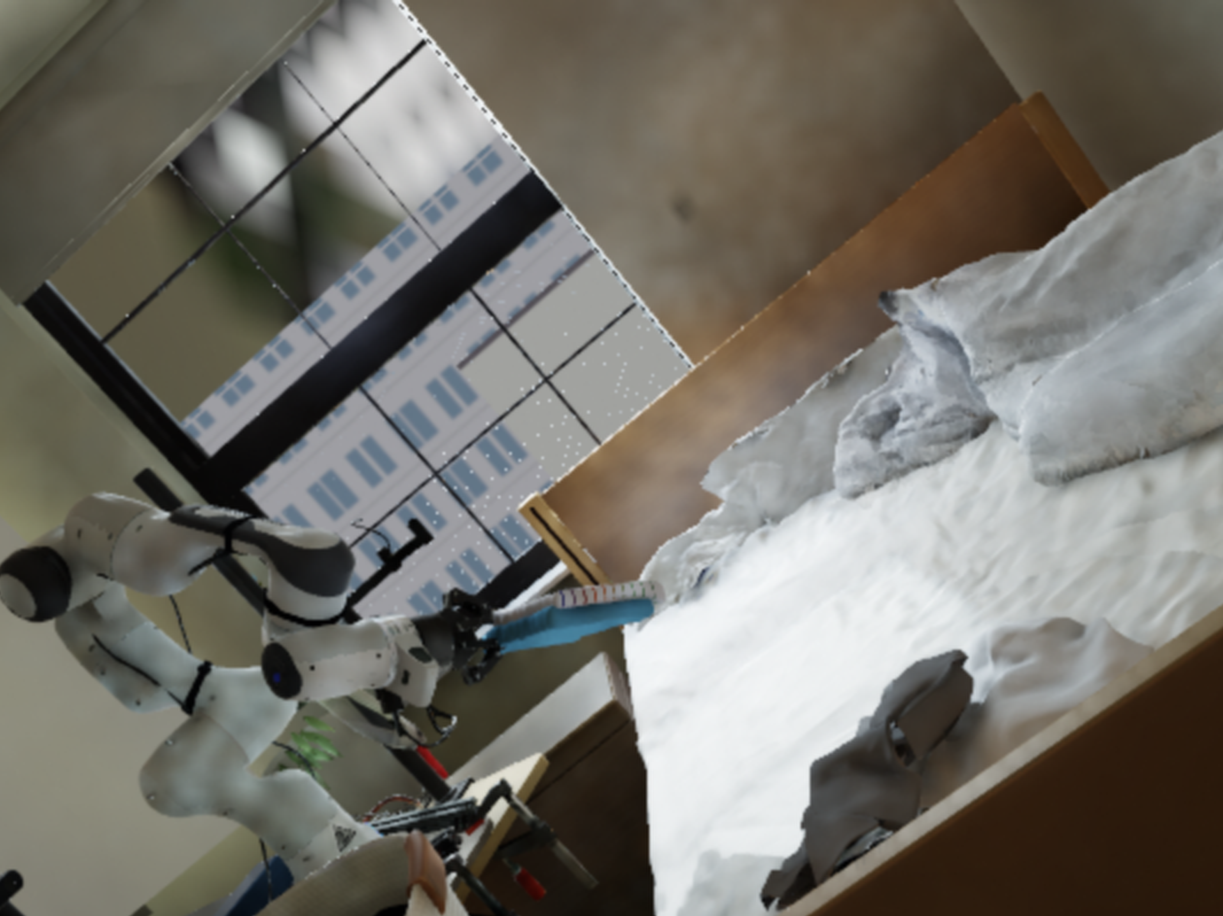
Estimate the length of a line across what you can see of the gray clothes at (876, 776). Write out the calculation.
Real size ≈ 32.6 cm
Edge pixels: (759, 898), (972, 678)
Size in pixels = sqrt((972 - 759)^2 + (898 - 678)^2) = 306 px
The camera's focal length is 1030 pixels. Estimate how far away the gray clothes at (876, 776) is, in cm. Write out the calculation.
Depth = focal length * real size / size in pixels = 1030 * 32.6 / 306 = 109.7 cm
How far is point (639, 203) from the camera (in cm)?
248.3
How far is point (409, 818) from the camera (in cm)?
184.4
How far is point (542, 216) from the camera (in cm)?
259.2
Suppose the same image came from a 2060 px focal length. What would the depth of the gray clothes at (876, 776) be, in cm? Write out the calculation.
Depth = focal length * real size / size in pixels = 2060 * 32.6 / 306 = 219.5 cm
